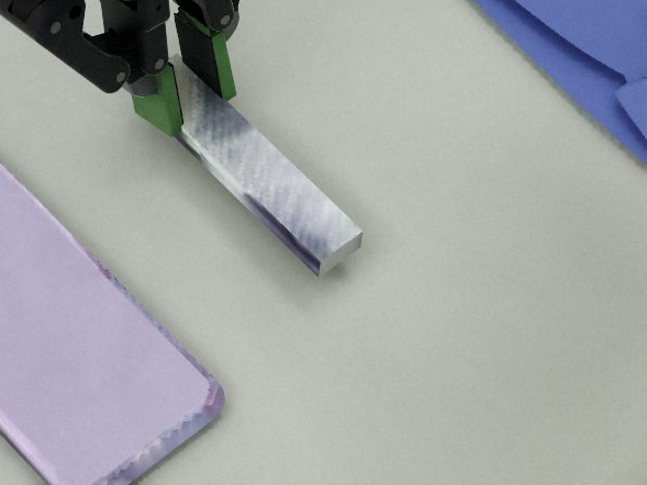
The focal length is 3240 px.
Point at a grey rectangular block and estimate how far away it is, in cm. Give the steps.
Position in the image: (303, 227)
Endpoints: (228, 190), (272, 144)
Apparent size = √((272 − 228)² + (190 − 144)²) = 64 px
Physical size ≈ 2.5 cm
Distance = focal length × physical size ÷ apparent size = 3240 × 2.5 ÷ 64 = 126.6 cm
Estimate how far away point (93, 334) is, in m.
1.237
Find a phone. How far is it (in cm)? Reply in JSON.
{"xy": [12, 269], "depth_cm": 125.2}
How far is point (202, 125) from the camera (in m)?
1.278
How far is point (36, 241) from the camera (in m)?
1.259
